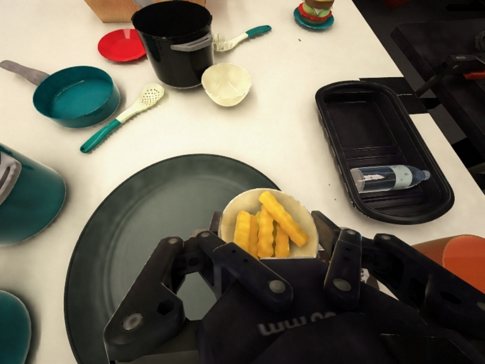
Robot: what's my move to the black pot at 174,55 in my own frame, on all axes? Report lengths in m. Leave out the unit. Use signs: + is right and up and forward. (-0.114, +0.190, +0.143)
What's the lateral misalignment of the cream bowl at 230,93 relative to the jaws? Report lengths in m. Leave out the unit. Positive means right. -0.035
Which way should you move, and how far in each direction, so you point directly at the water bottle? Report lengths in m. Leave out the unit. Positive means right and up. (+0.176, +0.023)
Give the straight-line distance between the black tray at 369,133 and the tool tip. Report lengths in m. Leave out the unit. 0.274
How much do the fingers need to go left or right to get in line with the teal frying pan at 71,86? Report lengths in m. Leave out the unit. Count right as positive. -0.313
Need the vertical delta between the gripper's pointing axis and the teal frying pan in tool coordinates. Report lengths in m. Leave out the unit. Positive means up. +0.162
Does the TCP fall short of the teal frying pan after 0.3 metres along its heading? nope
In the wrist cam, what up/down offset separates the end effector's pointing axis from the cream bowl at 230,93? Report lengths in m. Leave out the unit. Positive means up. +0.154
